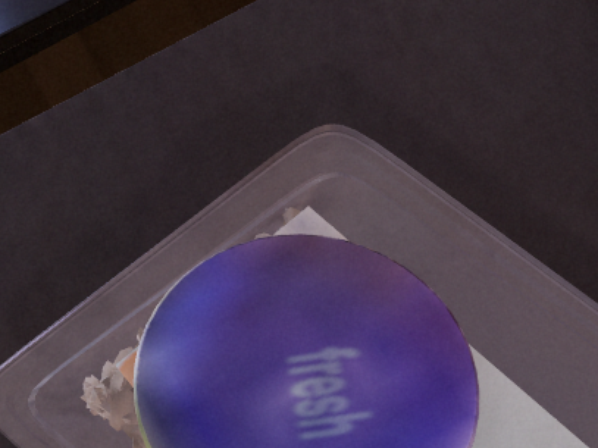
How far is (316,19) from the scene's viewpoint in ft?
1.840

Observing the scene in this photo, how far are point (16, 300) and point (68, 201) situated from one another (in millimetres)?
44

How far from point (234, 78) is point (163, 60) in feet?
0.096

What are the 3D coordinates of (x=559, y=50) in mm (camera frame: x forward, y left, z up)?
(556, -101, 67)

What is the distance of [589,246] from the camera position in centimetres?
53.2

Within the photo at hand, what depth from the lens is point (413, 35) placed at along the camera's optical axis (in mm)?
558

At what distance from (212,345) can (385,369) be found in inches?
1.94

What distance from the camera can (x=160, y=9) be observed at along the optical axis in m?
1.394

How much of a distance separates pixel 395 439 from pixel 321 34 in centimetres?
22.0

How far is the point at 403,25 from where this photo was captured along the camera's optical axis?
56.0cm

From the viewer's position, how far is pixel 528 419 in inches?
17.69

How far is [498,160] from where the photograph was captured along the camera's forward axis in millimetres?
542

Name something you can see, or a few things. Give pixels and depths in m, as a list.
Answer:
- tub (304, 398): 0.390 m

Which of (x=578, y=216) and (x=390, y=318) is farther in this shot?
(x=578, y=216)

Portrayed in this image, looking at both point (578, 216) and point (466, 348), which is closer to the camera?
point (466, 348)

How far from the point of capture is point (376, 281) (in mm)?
400

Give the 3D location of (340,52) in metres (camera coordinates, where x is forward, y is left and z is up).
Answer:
(0.556, -0.016, 0.068)
